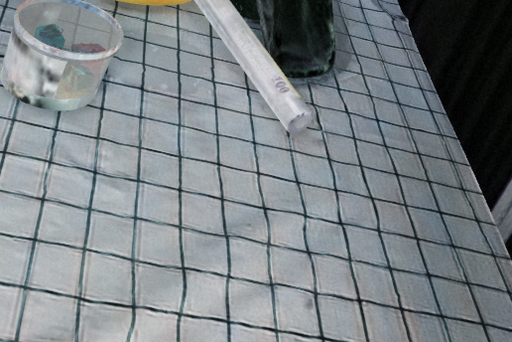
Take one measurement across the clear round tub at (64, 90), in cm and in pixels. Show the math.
Real size ≈ 9.1 cm
Edge pixels: (3, 61), (98, 88)
Size in the image = sqrt((98 - 3)^2 + (88 - 61)^2) = 99 px
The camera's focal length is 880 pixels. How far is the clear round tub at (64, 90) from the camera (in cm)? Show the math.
Distance from the camera = focal length * real size / size in the image = 880 * 9.1 / 99 = 80.9 cm
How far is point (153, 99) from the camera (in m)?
0.879
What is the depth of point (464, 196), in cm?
90.9
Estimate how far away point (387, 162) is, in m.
0.919
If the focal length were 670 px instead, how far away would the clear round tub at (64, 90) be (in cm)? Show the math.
Distance from the camera = focal length * real size / size in the image = 670 * 9.1 / 99 = 61.6 cm
